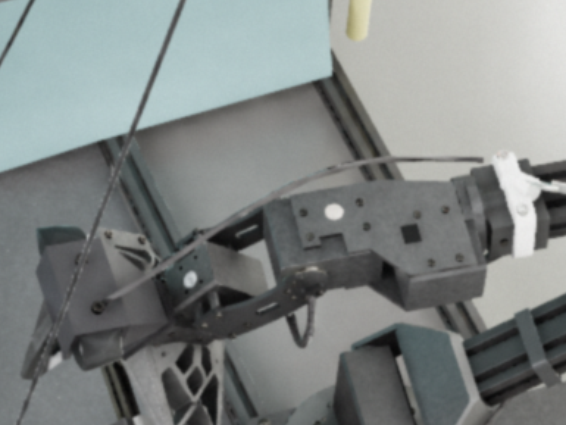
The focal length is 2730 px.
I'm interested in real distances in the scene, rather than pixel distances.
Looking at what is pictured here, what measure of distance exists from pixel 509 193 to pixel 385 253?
79mm

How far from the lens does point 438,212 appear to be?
1516mm

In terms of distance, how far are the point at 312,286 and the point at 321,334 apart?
0.396m

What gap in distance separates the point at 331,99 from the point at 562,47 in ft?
0.913

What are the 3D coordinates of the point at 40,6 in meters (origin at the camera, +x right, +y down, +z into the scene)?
(-0.168, -0.142, 1.888)

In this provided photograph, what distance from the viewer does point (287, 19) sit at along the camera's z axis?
6.518ft

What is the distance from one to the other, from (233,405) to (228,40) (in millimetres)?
289

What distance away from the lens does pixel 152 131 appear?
2.016 meters

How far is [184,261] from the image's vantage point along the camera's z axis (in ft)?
5.027

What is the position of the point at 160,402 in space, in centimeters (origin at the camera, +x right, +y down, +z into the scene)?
(-6.9, 10.7, 153.9)

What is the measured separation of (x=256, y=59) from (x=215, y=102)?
0.043 metres

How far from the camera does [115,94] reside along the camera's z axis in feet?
6.463

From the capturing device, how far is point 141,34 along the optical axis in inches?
76.65

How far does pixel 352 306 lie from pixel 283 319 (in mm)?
50

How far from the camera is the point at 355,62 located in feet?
8.903

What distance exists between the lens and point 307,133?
2.022 meters

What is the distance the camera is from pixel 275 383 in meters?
1.881

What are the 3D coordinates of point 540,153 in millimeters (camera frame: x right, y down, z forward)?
(218, -50, 2321)
